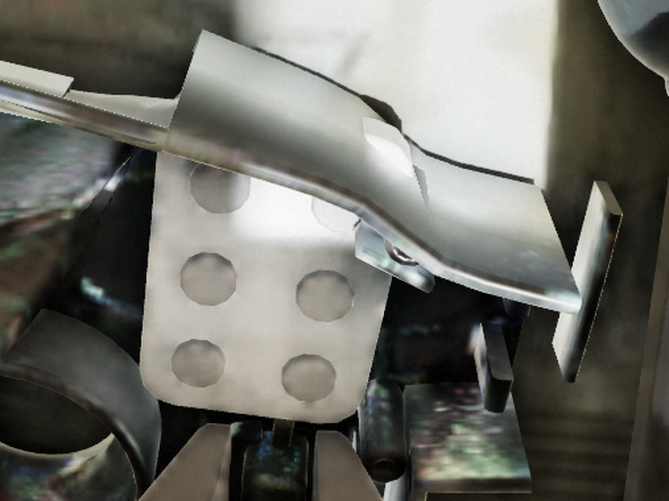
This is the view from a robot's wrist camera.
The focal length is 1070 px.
What's the distance from my viewpoint to the surface at (x=461, y=162)?
10.8 centimeters
Tell me: the surface at (x=466, y=497) or the surface at (x=132, y=148), which is nearer the camera?
the surface at (x=132, y=148)
what depth is the surface at (x=539, y=202) at
10.4 centimeters
Could you estimate how far the surface at (x=306, y=266) is from the camera?
10.2 centimeters
Which lies at the greater depth: the surface at (x=478, y=427) or the surface at (x=665, y=448)?
the surface at (x=478, y=427)
The surface at (x=665, y=448) and the surface at (x=132, y=148): distance?
5.5 centimeters
how far is it the surface at (x=478, y=427) to the surface at (x=539, y=202)
2.3 centimeters
